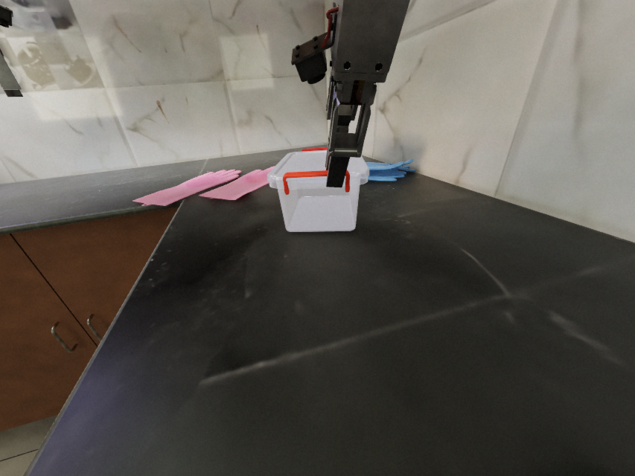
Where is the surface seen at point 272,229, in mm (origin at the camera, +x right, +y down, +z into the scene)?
(-78, -14, 395)

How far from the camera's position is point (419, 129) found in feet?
2.00

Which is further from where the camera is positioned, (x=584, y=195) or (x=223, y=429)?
(x=584, y=195)

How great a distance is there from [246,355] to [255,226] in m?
0.25

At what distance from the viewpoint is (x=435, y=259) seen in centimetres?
29.9

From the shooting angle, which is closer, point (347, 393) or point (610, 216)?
point (347, 393)

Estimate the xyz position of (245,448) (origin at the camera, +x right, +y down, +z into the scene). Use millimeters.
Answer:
(-44, 127, 139)

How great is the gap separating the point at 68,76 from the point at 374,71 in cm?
124.1

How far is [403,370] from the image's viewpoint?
0.18 meters

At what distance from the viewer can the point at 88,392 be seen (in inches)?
6.61

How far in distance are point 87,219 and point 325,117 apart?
1026mm

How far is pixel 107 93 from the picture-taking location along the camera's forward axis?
0.86m

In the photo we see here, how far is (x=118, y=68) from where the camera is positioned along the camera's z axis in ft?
2.77

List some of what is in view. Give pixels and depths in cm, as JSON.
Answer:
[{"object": "pink rubber glove", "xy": [160, 198], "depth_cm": 57.5}, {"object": "clear plastic box", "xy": [313, 202], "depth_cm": 34.8}]

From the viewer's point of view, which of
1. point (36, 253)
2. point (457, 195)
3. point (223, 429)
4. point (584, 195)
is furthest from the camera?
point (36, 253)

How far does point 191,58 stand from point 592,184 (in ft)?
3.99

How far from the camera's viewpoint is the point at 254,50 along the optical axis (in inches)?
37.77

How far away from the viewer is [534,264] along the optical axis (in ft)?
0.93
